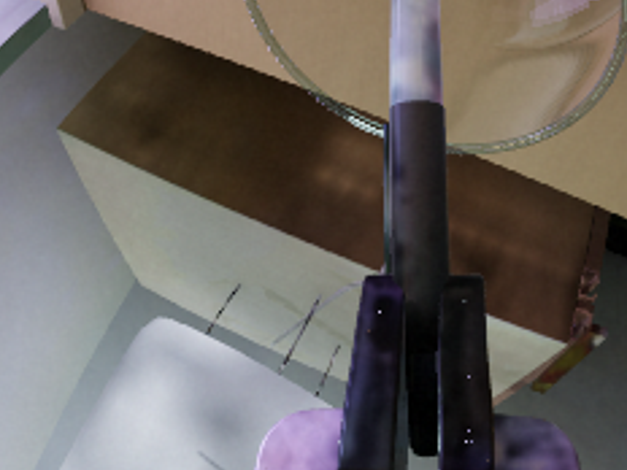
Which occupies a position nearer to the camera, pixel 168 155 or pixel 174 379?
pixel 174 379

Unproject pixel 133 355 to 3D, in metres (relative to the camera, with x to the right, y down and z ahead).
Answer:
(-0.173, 0.112, 0.496)

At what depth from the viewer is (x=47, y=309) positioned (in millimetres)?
870

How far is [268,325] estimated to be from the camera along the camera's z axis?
0.739 meters

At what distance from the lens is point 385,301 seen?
0.085m

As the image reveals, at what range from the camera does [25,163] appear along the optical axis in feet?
2.265

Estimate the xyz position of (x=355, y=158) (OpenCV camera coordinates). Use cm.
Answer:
(4.0, -7.5, 52.8)

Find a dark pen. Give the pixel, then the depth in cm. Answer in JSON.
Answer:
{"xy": [404, 228], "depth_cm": 8.6}

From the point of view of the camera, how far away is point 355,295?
53.1 centimetres

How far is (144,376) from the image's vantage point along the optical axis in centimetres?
46.3

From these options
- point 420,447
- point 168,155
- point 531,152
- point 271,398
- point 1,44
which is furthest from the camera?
point 168,155

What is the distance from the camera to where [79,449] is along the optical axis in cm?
45.4

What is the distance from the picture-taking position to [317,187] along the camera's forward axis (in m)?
0.510

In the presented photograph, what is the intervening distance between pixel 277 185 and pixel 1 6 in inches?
11.71

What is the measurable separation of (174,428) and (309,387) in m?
0.677

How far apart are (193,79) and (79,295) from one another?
568 millimetres

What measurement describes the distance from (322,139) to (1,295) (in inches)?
21.75

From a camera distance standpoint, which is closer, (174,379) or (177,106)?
(174,379)
